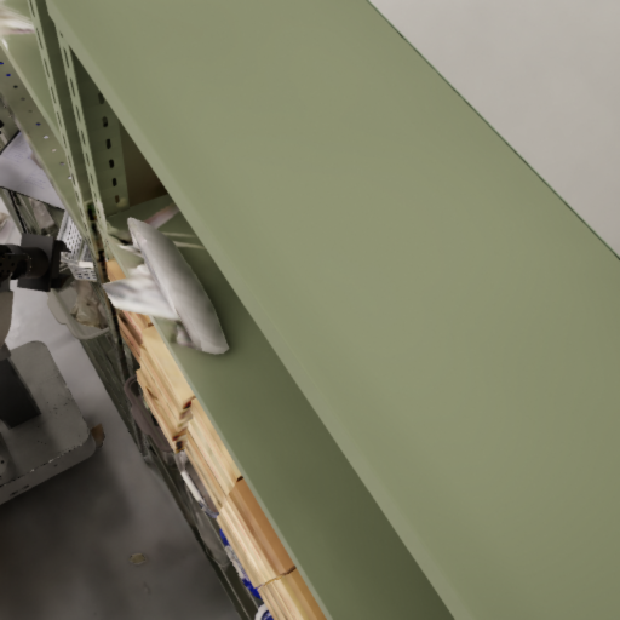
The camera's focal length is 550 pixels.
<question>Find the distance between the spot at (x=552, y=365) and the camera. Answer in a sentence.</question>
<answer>The camera is 48.2 centimeters from the spot at (x=552, y=365).</answer>
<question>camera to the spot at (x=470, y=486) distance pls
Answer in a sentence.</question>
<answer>It's roughly 41.1 centimeters from the lens.</answer>
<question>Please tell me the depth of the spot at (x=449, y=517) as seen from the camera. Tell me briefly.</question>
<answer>39.6 centimeters or so.</answer>
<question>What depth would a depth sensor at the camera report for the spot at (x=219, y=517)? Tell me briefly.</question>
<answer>104.0 centimeters.</answer>
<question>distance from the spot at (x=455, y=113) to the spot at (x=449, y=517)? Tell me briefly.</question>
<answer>Somewhere around 44.6 centimeters.</answer>
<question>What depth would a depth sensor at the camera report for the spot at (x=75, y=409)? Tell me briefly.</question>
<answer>215.7 centimeters from the camera.</answer>
